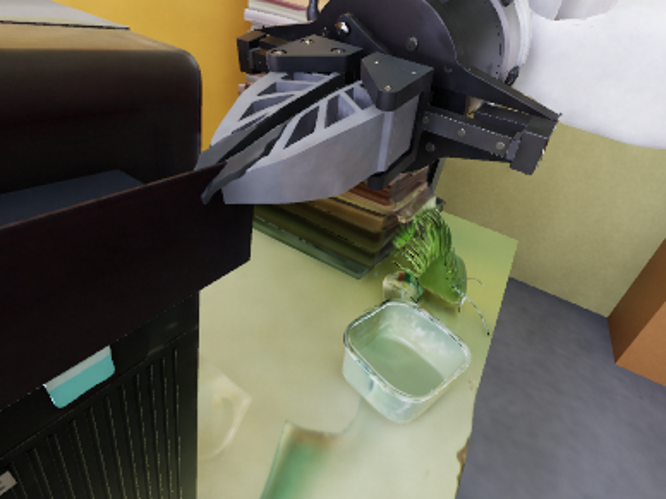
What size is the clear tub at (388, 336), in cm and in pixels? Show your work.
Physical size ≈ 13.7 cm
Edges: (360, 316), (440, 396)
Size in the image = √((440 - 360)² + (396 - 316)²) = 113 px
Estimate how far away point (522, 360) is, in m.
1.725
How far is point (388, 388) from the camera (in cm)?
42.0
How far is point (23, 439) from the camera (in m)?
0.144
